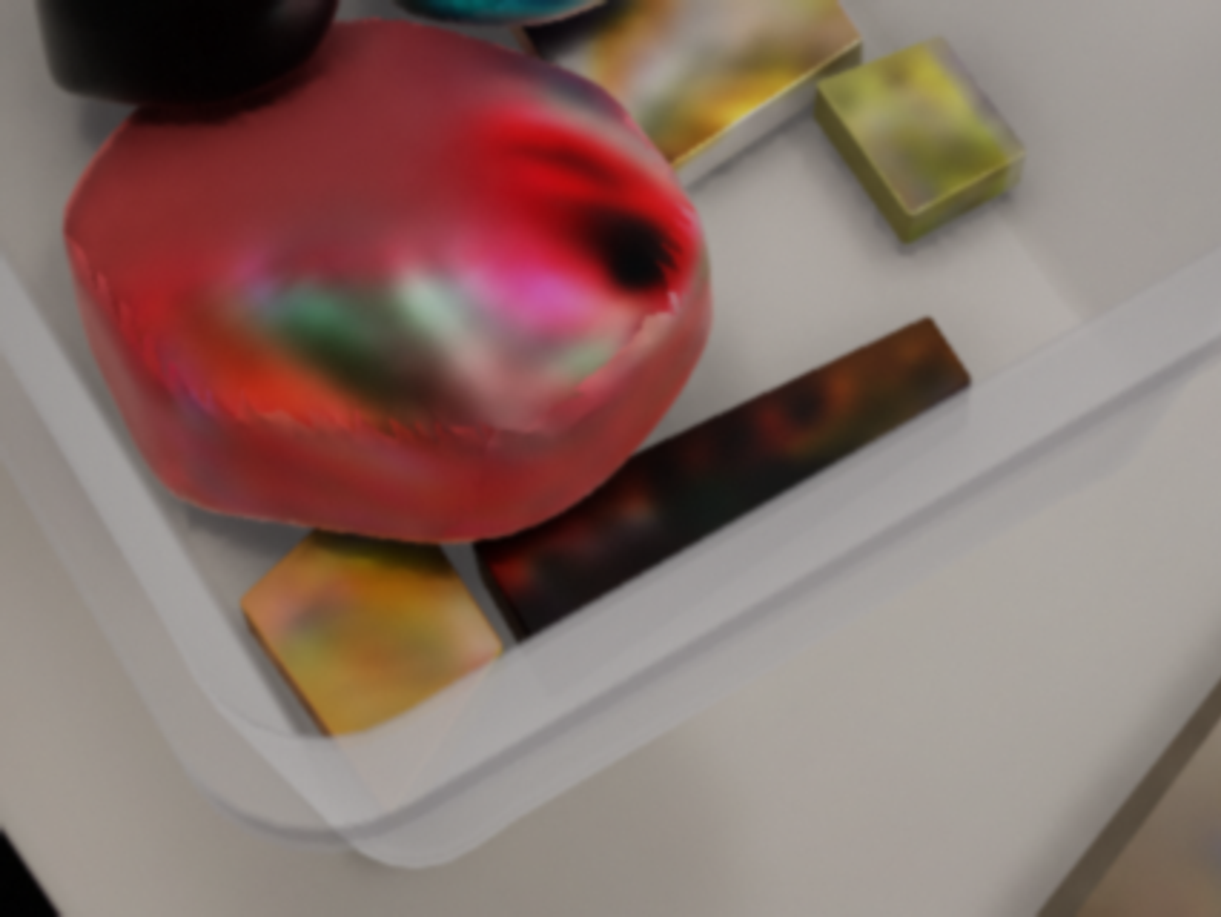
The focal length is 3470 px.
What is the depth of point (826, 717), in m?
0.572
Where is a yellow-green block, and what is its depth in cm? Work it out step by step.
Position in the image: (930, 167)
Edge pixels: (858, 66), (963, 214)
Size in pixels = √((963 - 858)² + (214 - 66)²) = 181 px
True size ≈ 3.2 cm
Depth = focal length · true size / size in pixels = 3470 · 3.2 / 181 = 61.3 cm
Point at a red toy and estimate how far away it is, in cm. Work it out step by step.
Position in the image: (374, 273)
Edge pixels: (120, 411), (670, 169)
Size in pixels = √((670 - 120)² + (411 - 169)²) = 601 px
True size ≈ 10.1 cm
Depth = focal length · true size / size in pixels = 3470 · 10.1 / 601 = 58.3 cm
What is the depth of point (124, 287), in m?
0.567
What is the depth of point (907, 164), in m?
0.600
